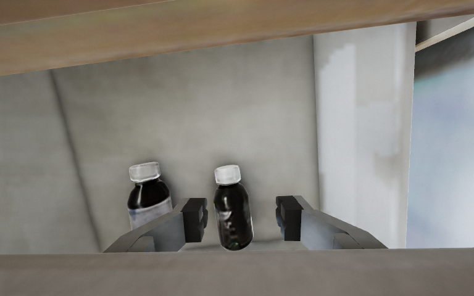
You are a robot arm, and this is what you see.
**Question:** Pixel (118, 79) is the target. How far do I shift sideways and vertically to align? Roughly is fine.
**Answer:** left by 16 cm, up by 11 cm

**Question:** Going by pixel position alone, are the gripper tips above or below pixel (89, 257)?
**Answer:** above

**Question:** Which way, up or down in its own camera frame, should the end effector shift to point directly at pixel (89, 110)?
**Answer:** up

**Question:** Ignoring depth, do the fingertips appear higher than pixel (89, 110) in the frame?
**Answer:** no

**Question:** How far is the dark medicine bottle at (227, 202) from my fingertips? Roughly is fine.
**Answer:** 7 cm

